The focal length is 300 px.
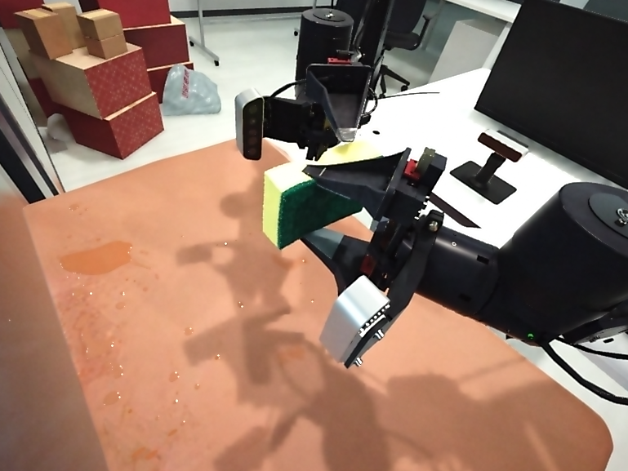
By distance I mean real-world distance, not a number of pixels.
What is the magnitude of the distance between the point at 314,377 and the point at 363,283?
0.242 m

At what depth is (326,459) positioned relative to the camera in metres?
0.319

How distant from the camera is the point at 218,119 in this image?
6.288ft

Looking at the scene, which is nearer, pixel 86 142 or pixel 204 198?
pixel 204 198

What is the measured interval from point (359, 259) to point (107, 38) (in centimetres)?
159.7

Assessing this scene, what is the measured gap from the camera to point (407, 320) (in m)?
0.440

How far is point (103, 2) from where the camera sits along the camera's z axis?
139.4 cm

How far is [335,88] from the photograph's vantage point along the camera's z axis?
0.277m

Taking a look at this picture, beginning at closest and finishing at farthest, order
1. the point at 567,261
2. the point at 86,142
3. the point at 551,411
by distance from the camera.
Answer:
1. the point at 567,261
2. the point at 551,411
3. the point at 86,142

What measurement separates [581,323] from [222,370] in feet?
1.077

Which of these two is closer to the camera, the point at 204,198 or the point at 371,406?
the point at 371,406

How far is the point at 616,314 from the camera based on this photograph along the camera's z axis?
0.225 metres

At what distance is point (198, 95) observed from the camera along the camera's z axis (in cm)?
184.8

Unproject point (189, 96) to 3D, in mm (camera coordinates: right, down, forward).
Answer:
(-820, -904, 1830)

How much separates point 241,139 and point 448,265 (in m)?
0.230

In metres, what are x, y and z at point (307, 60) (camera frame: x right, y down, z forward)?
(-0.010, -0.207, 0.340)

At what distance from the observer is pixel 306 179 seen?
0.224 meters
